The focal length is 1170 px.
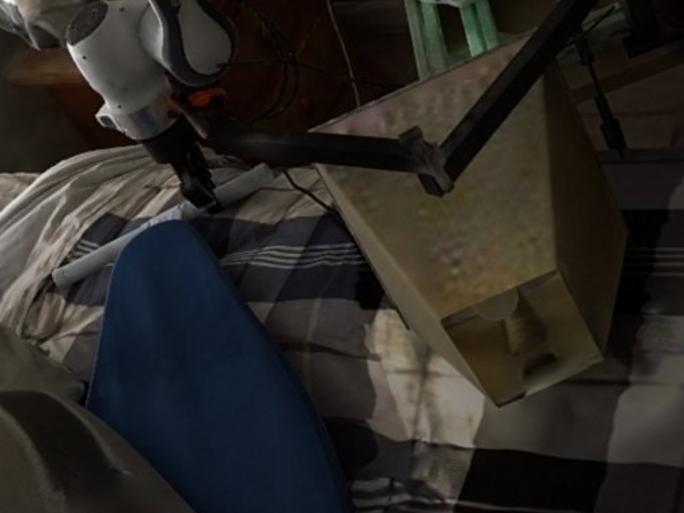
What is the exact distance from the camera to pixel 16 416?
1209mm

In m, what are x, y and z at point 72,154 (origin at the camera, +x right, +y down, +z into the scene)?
(-0.599, -0.228, 2.628)

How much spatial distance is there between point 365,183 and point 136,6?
535mm

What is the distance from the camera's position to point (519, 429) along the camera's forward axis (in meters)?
1.269

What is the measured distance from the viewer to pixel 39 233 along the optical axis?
6.091 feet

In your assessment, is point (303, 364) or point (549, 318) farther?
point (303, 364)

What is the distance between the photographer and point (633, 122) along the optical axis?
247.4 cm

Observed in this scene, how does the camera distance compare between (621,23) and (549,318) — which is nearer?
(549,318)

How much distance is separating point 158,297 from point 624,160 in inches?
24.78

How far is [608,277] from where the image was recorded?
45.78 inches

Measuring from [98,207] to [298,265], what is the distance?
417mm

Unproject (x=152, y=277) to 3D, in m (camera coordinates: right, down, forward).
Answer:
(-0.254, 0.028, 1.584)

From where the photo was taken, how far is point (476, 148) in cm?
105.5

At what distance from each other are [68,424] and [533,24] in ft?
2.648

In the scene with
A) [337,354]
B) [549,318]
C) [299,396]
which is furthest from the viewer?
[337,354]

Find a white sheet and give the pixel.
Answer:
[32, 225]

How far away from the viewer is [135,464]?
1.208m

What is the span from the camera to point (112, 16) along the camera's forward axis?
1.487 m
